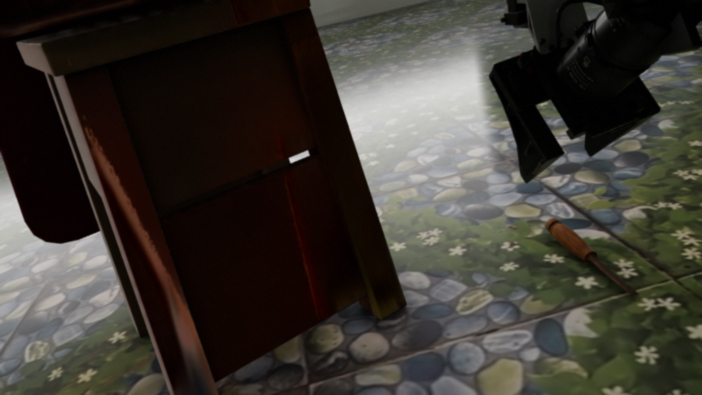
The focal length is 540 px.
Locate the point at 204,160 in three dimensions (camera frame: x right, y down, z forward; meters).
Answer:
(-0.127, -0.032, 0.467)

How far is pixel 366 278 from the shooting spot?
57.8 cm

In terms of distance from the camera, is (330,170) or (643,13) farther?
(330,170)

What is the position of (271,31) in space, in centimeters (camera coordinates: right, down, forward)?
(-7.0, -14.6, 47.5)

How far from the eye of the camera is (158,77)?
0.433 metres

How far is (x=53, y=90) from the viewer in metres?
0.538

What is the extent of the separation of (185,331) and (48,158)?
29.8 cm

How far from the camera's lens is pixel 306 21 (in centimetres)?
47.9

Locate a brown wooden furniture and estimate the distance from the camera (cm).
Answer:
(192, 267), 48.1 cm

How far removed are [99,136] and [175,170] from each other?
0.221ft

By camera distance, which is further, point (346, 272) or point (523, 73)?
point (346, 272)

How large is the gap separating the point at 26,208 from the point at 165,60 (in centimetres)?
32.8

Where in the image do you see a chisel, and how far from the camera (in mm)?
[567,233], 641 mm

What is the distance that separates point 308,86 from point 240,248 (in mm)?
163

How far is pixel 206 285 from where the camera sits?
1.612 ft

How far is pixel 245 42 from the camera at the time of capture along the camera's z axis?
1.525ft

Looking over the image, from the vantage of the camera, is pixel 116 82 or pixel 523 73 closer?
pixel 116 82

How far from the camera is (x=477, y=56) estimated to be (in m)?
1.666

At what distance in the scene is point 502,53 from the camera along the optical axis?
5.353 feet
